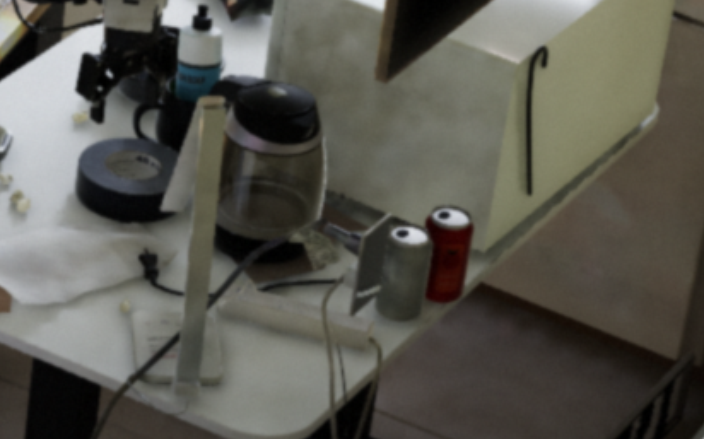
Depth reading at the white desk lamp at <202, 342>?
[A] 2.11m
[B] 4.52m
[B] 4.52m
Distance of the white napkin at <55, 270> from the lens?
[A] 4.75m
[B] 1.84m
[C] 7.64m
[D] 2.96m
[A] 4.75m
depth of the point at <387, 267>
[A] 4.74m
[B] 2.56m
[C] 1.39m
[A] 4.74m
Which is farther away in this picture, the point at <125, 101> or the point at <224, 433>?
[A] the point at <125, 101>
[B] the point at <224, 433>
[A] the point at <125, 101>
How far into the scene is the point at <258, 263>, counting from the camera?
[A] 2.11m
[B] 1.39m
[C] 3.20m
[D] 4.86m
[D] 4.86m
